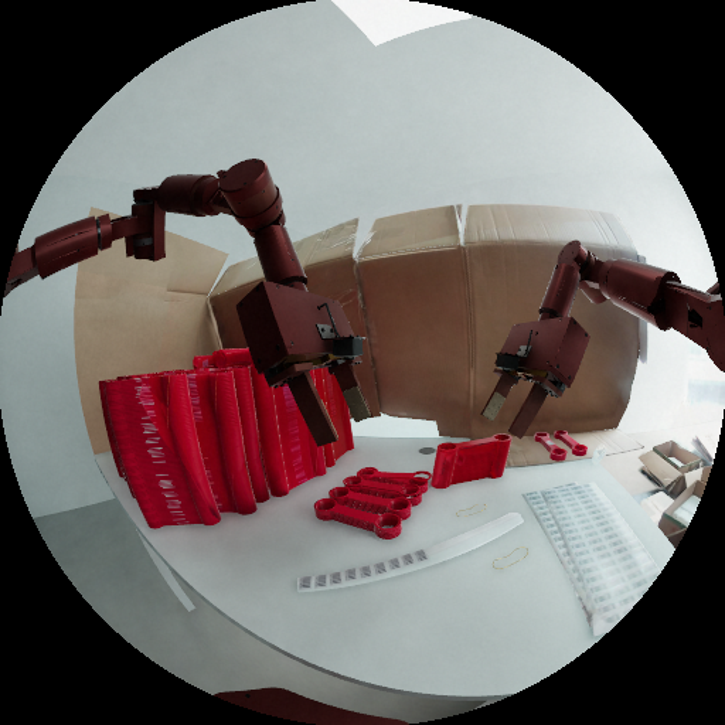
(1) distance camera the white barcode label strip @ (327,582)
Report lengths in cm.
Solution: 21 centimeters
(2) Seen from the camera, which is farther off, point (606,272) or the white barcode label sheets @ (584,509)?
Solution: the white barcode label sheets @ (584,509)
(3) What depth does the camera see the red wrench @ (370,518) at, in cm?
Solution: 32 centimeters
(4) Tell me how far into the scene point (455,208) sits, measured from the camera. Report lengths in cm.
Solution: 52 centimeters
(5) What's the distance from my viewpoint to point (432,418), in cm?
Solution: 66 centimeters
